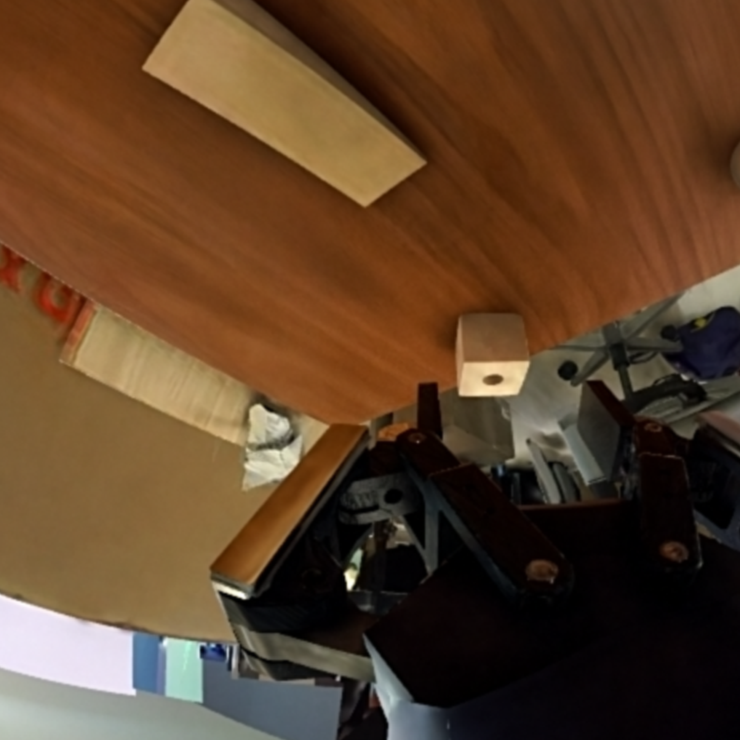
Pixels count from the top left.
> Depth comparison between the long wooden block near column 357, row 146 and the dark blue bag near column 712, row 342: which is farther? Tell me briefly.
The dark blue bag is the more distant one.
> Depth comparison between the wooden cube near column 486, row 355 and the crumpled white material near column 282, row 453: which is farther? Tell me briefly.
The crumpled white material is the more distant one.
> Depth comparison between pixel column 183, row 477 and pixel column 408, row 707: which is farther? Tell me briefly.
Pixel column 183, row 477 is the more distant one.
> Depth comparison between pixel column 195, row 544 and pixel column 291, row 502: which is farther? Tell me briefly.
Pixel column 195, row 544 is the more distant one.
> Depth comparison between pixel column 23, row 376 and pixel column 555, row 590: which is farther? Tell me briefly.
Pixel column 23, row 376 is the more distant one.
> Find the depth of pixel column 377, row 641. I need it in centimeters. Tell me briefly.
Approximately 6.6 centimeters.
